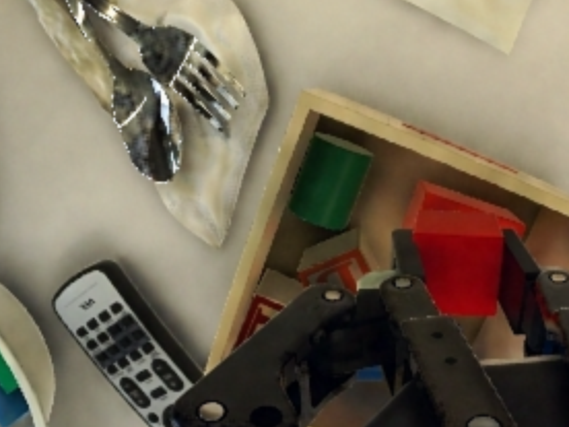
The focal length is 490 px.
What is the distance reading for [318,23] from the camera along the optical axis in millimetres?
212

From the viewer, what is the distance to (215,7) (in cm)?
21.1

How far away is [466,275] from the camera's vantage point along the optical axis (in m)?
0.149

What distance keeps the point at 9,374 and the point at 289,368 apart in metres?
0.238

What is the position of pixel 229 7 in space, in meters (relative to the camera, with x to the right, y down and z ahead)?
(-0.028, -0.093, 0.209)

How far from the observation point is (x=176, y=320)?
26.5 cm

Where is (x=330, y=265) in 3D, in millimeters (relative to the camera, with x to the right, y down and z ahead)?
(19, 22, 205)

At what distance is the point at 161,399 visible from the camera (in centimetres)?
25.6

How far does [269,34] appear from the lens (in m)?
0.217

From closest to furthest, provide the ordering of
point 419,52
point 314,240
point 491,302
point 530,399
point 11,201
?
point 530,399 → point 491,302 → point 419,52 → point 314,240 → point 11,201

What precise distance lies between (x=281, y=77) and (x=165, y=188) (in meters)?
0.079

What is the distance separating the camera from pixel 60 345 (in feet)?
0.940

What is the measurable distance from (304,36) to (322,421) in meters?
0.174

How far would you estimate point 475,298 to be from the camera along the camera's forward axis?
150 millimetres

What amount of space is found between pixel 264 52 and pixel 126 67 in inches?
2.77

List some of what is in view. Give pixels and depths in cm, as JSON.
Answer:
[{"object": "steel fork", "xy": [170, 44], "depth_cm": 22.0}, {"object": "green cylinder", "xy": [324, 161], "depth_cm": 19.7}, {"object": "metal cutlery", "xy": [149, 102], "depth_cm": 23.1}]

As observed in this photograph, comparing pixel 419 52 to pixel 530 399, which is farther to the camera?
pixel 419 52

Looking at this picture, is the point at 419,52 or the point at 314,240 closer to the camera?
the point at 419,52
